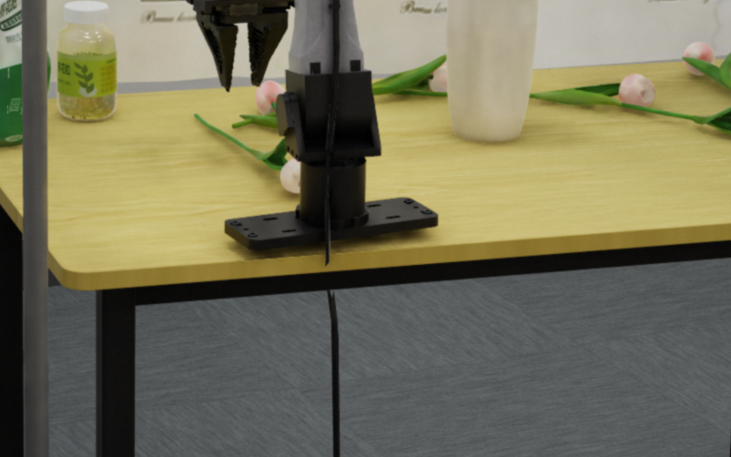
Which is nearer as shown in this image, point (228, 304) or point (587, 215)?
point (587, 215)

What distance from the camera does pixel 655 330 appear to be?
16.149 feet

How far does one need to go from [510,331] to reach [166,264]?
2.112 meters

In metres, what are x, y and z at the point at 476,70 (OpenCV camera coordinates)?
(0.117, -0.166, 3.216)

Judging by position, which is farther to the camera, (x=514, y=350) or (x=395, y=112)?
(x=514, y=350)

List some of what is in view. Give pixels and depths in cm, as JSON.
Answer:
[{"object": "white vase", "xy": [498, 81], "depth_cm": 321.8}, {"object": "pink tulip", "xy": [291, 170], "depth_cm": 303.2}, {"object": "clear jar", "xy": [81, 62], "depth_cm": 326.2}]

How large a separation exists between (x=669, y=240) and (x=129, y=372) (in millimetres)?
542

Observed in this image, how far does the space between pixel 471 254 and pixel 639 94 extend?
51.6cm

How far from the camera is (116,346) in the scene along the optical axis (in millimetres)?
2880

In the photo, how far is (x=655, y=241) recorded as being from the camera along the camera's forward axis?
9.769 feet

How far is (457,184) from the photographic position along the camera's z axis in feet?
10.167

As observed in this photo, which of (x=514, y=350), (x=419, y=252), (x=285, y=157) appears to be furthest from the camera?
(x=514, y=350)

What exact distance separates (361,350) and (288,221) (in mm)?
1913

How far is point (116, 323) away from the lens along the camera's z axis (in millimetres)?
2873

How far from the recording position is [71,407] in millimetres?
4526

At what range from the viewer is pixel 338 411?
2874 mm

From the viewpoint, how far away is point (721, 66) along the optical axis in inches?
137.27

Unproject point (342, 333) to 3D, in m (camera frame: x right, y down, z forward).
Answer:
(-0.036, 0.167, 4.867)
